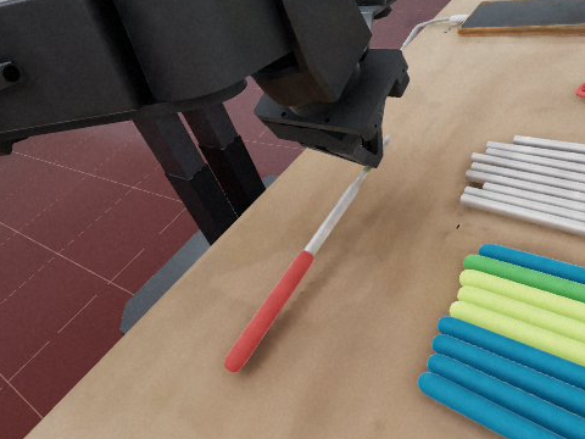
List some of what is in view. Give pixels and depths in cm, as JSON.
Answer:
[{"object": "green handle grip", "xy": [506, 273], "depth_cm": 30.8}, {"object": "blue grip", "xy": [522, 351], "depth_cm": 26.7}]

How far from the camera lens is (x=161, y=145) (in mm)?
844

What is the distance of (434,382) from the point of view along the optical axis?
10.67 inches

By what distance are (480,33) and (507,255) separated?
14.61 inches

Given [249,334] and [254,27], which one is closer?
[254,27]

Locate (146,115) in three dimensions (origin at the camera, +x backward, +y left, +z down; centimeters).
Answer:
(-25.0, 7.6, -5.5)

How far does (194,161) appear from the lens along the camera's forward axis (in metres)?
0.872

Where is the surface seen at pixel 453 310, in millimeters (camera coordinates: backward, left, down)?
(-302, -104, 58)

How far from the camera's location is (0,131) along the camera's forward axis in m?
0.262

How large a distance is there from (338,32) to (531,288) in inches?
7.77

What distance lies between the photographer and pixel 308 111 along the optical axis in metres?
0.316

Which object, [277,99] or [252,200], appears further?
[252,200]

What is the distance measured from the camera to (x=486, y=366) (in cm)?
26.9

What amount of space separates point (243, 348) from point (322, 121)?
16.3cm

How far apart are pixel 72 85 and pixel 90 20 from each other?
3.7cm

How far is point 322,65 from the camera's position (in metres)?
0.268

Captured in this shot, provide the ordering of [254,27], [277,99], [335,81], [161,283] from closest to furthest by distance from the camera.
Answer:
[254,27] < [335,81] < [277,99] < [161,283]

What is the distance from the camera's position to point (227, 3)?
0.728 feet
